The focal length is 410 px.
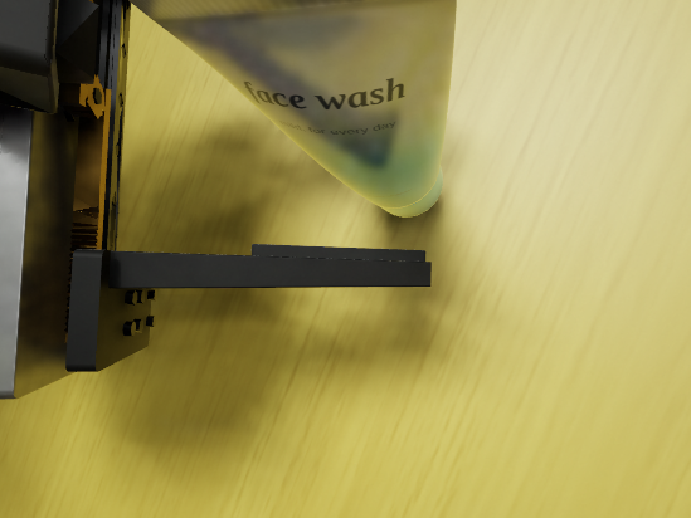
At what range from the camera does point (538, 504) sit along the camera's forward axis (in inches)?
6.11

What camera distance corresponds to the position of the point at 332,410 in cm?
18.2

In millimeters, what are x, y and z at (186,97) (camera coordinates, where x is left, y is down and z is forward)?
(84, -86, 217)

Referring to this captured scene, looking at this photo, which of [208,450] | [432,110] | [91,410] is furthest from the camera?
[91,410]

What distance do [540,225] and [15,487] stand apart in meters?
0.315

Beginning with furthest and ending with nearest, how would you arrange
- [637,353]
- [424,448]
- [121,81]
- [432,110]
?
[424,448] > [637,353] > [121,81] > [432,110]

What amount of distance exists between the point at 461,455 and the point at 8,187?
0.170m

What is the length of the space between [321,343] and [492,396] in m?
0.074

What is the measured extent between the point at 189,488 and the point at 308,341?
0.321ft

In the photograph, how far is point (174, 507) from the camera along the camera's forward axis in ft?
0.670

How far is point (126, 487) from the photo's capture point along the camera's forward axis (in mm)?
214

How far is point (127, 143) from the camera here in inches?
8.96

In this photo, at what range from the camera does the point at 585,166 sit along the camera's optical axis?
0.157 meters

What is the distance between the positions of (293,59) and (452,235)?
0.115 m

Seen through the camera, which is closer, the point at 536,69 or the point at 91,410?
the point at 536,69

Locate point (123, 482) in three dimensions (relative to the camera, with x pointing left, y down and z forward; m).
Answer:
(0.116, 0.117, 0.215)

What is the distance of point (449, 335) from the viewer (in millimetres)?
169

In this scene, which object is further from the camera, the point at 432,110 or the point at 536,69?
the point at 536,69

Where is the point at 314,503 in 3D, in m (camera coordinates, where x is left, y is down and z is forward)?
(0.014, 0.109, 0.182)

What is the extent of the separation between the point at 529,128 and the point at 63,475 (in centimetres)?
29.5

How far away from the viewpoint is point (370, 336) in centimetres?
17.9

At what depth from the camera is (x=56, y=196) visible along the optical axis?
0.100 m

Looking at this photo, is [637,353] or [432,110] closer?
[432,110]
